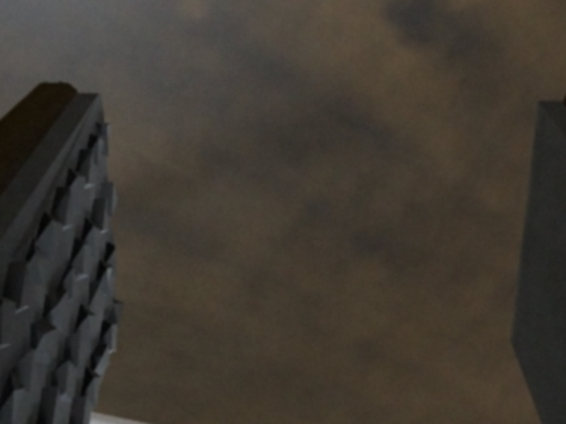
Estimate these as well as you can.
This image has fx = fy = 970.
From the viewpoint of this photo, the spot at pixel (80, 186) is 0.073 meters away.
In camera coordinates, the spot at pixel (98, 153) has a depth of 0.081 meters.
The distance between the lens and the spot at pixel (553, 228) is 0.079 meters.
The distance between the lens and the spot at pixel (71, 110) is 0.080 meters.
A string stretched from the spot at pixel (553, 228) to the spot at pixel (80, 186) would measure 0.038 meters.
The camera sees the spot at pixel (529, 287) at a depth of 0.087 meters.
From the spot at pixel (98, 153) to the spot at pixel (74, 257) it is 0.011 meters.
